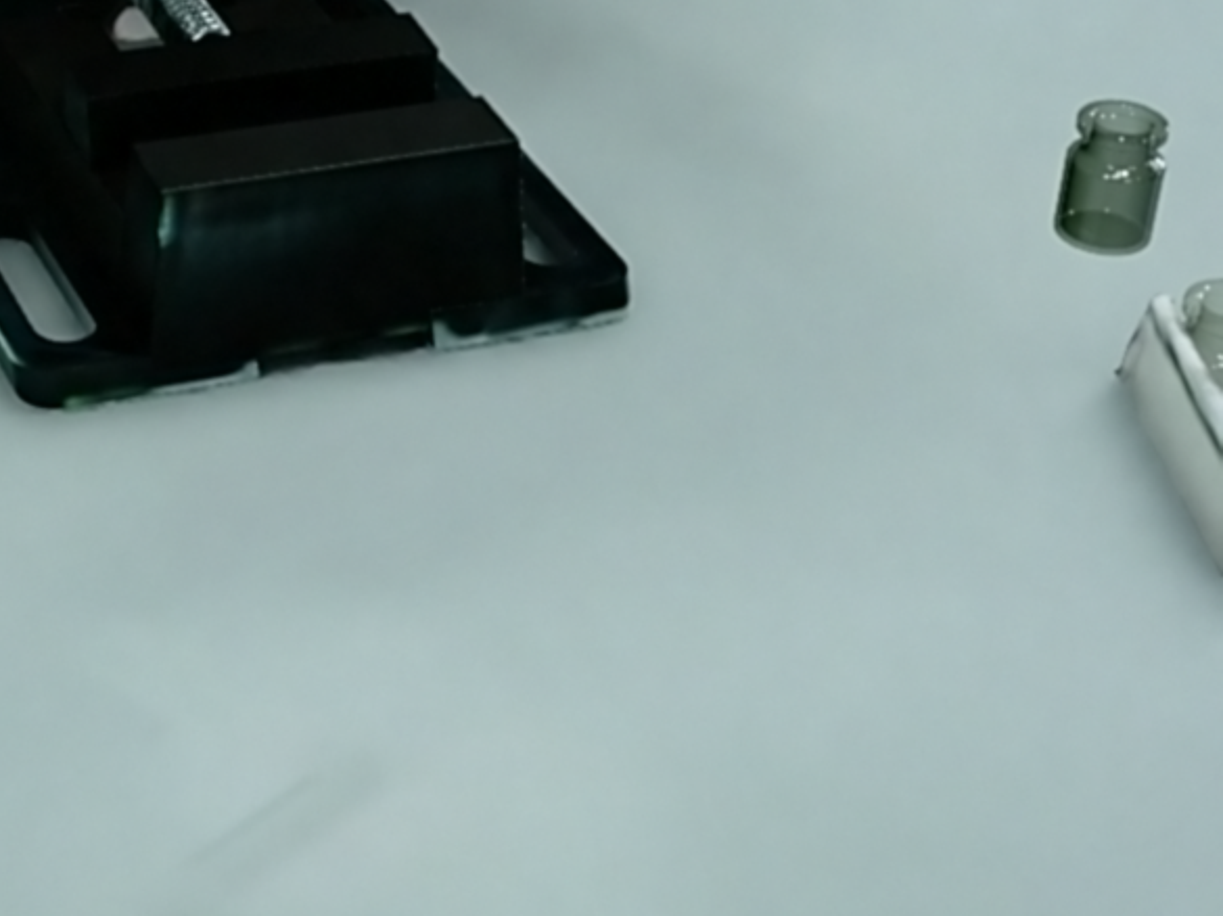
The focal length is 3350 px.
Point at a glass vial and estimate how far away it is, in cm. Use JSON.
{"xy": [1115, 132], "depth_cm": 72.9}
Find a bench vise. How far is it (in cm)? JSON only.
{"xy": [170, 170], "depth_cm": 66.7}
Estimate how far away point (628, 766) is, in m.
0.581
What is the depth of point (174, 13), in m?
0.746
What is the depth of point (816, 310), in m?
0.717
